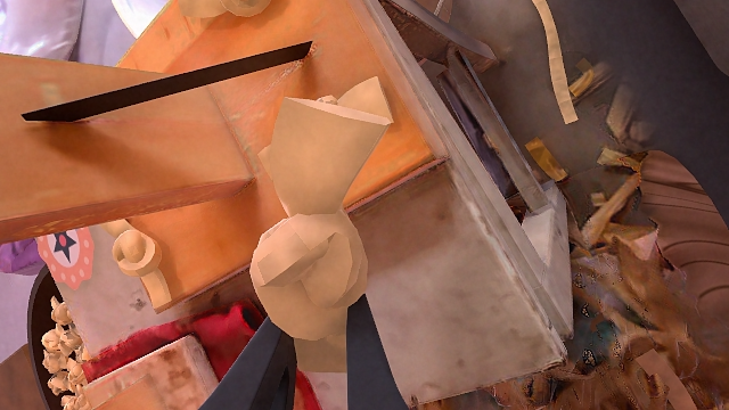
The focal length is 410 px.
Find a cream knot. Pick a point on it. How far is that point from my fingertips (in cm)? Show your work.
Where the fingertips would meet: pixel (323, 308), depth ~ 10.1 cm
Cream knot: pixel (312, 260), depth ~ 7.4 cm
Ahead = object depth - fingertip depth = 7.4 - 10.1 = -2.7 cm
Right of the fingertips ~ 0.1 cm
Down from the fingertips ~ -1.5 cm
Total distance = sqrt(ahead**2 + right**2 + down**2) = sqrt((-2.7)**2 + 0.1**2 + (-1.5)**2) = 3.1 cm
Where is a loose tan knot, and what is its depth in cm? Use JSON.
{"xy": [133, 261], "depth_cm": 23.5}
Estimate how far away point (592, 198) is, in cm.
53.8
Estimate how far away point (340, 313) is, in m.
0.09
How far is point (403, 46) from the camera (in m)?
0.24
